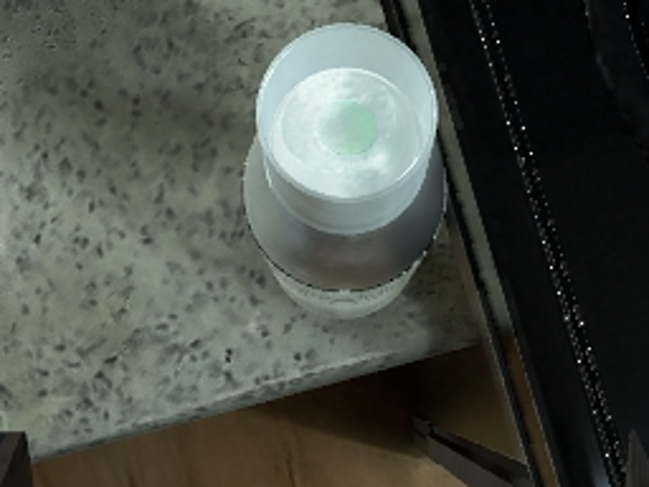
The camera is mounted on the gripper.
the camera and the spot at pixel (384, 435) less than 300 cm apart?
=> yes
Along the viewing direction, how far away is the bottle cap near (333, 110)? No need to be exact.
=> ~23 cm
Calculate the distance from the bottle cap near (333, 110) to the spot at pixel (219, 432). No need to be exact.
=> ~109 cm
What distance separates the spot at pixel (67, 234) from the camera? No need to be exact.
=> ~44 cm
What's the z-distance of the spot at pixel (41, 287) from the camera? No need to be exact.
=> ~44 cm
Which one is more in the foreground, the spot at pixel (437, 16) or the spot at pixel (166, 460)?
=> the spot at pixel (437, 16)
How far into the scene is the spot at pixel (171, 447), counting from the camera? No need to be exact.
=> ~129 cm
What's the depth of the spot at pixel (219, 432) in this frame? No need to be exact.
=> ~129 cm
